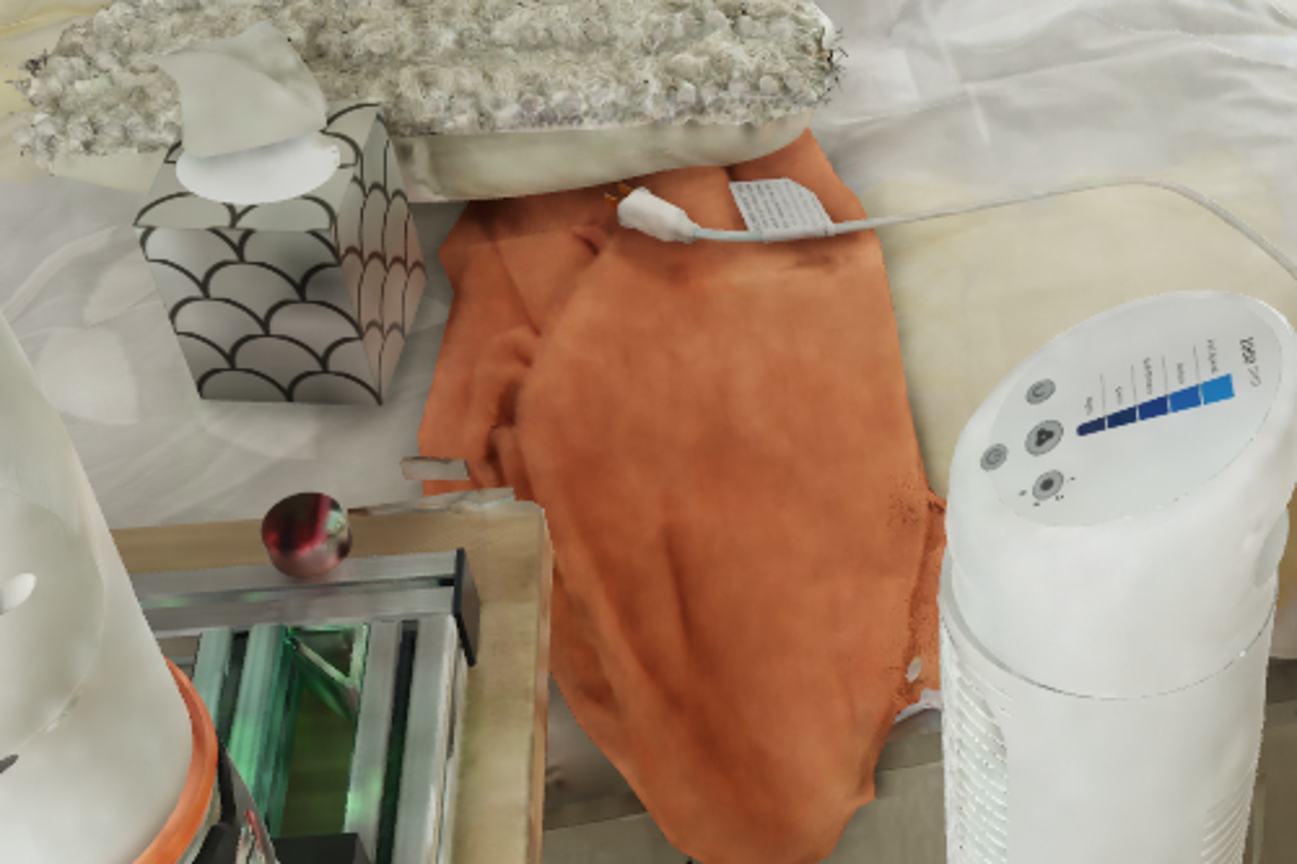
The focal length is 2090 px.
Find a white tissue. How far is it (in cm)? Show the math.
Position in the image: (242, 71)
Edge pixels: (181, 111), (308, 69)
Apparent size = √((308 − 181)² + (111 − 69)²) = 134 px
Physical size ≈ 7.4 cm
Depth = focal length × physical size ÷ apparent size = 2090 × 7.4 ÷ 134 = 115.4 cm
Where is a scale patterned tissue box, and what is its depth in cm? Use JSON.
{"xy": [328, 214], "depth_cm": 112.8}
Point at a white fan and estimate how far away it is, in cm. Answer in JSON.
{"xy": [1140, 403], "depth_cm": 76.2}
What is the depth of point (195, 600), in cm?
96.0
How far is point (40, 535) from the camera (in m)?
0.473
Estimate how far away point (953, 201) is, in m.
1.296
